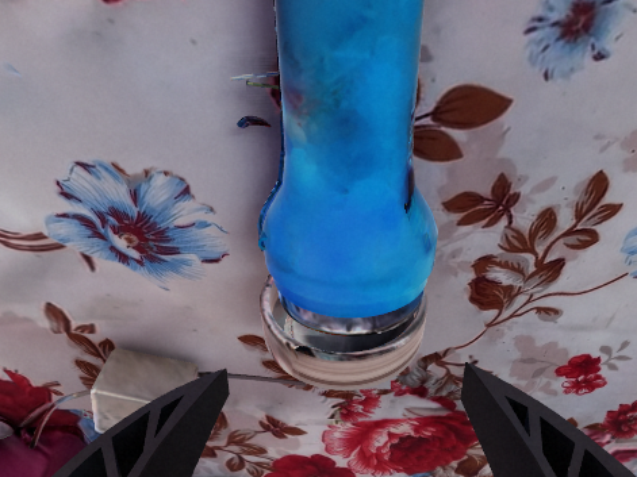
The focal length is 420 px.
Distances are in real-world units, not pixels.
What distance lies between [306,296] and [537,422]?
7.1cm

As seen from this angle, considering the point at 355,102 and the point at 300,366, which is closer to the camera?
the point at 355,102

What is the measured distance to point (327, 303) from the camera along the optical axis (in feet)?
0.416

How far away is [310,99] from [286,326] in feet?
0.287

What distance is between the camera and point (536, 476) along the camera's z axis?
9.5cm

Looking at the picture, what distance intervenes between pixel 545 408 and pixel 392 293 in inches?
2.04

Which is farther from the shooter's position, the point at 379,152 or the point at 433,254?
the point at 433,254

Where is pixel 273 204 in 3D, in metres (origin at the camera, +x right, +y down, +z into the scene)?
(-0.014, -0.011, 0.134)

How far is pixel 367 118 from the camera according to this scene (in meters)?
0.103

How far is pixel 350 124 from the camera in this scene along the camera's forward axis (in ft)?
0.341

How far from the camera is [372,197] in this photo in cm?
11.4

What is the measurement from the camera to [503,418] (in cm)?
11.0

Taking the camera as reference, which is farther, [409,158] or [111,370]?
[111,370]

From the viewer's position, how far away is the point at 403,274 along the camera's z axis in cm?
12.3

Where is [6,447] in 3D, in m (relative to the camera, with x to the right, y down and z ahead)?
(-0.186, 0.125, 0.265)

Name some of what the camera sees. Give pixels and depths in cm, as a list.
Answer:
- blue flashlight housing (321, 256): 11.9 cm
- small round cup (295, 314): 13.4 cm

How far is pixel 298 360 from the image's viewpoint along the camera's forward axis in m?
0.136
